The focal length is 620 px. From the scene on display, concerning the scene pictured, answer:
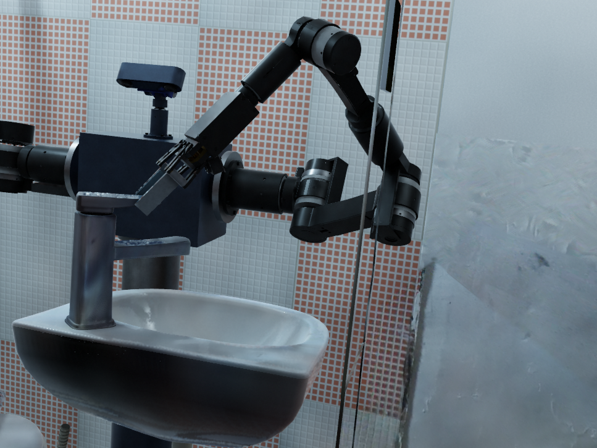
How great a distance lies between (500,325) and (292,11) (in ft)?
3.59

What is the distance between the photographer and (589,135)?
5.403 feet

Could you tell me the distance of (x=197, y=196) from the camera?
1.36m

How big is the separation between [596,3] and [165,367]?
1445mm

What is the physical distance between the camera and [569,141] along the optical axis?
1661 mm

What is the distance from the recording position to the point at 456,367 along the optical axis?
183.5 cm

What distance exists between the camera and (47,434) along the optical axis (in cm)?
224.0

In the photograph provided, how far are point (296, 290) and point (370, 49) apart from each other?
75.4 cm

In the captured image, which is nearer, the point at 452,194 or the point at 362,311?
the point at 452,194

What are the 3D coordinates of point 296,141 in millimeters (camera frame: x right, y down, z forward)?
(-7, -249, 1847)

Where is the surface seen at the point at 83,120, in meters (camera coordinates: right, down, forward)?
(-0.702, -0.338, 2.009)

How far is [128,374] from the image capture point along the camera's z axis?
84.4 cm

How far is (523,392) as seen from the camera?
1.80 meters

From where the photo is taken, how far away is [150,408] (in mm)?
859

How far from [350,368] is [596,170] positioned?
0.92 m

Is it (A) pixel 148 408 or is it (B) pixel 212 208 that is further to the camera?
(B) pixel 212 208
